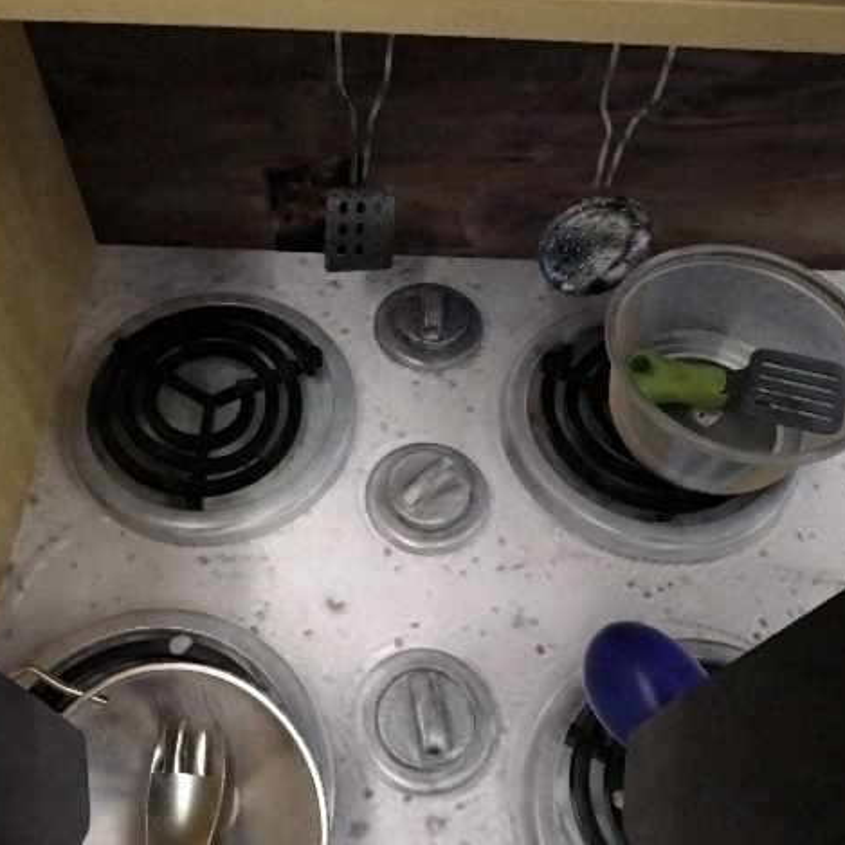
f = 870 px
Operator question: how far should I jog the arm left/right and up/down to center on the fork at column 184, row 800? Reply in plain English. 55 mm to the left and 120 mm down to line up with the fork at column 184, row 800.
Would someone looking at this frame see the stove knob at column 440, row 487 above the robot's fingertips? Yes.
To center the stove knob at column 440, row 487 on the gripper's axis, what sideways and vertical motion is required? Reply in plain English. The sideways and vertical offset from the gripper's axis to the stove knob at column 440, row 487 is 37 mm to the right and 44 mm down.
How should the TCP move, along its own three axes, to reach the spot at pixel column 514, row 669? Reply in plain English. In the end effector's own frame, reaching the spot at pixel column 514, row 669 takes a move of 64 mm to the right, 107 mm down and 230 mm forward.
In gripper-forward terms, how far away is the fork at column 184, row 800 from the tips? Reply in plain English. 167 mm along the approach axis.
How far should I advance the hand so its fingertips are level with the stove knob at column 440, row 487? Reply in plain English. Estimated 271 mm.
